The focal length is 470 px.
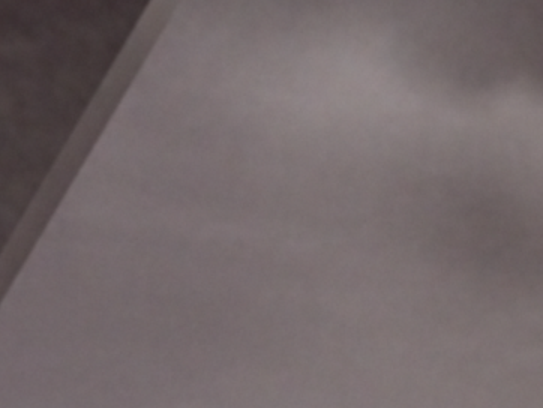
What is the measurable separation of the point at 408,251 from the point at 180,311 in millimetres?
55

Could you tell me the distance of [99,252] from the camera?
10.9cm

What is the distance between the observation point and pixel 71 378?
11.2 centimetres

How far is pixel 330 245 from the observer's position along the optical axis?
10.7 cm

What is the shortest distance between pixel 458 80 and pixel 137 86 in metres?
0.070

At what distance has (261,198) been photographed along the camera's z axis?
4.18 inches

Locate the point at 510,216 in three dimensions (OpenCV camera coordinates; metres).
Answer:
(0.055, 0.003, 0.105)

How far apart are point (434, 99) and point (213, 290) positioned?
6.6 centimetres

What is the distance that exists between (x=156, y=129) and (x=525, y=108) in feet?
0.267

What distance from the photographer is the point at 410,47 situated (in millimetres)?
102

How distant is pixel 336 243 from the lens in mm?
107

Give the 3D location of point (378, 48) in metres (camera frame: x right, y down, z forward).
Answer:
(0.023, -0.033, 0.102)

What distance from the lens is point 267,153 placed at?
105mm

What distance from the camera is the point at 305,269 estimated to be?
0.353 feet

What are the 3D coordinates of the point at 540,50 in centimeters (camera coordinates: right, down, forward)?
(5.8, -3.3, 10.1)

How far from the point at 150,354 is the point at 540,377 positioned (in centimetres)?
9.6

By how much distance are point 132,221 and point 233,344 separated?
37 millimetres

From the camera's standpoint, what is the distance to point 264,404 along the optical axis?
0.365ft
